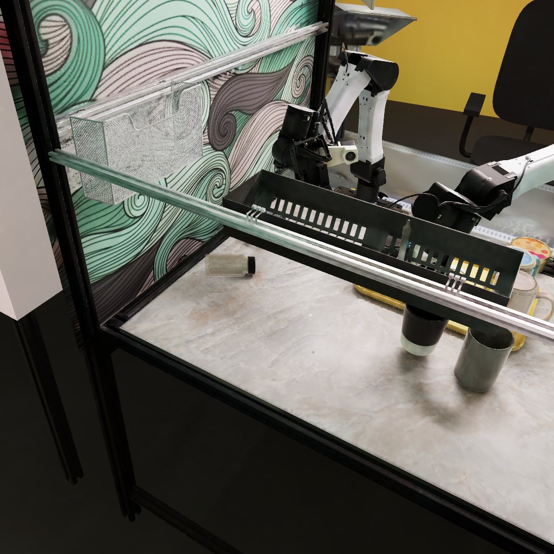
**What's the distance from my viewpoint to the spot at x=34, y=67 (m)?**
0.779

**Which has the larger depth value, the spot at x=415, y=401 or the translucent container at pixel x=228, y=263?**
translucent container at pixel x=228, y=263

**depth check: the spot at x=55, y=163 vs the spot at x=120, y=410, which is farther**
spot at x=120, y=410

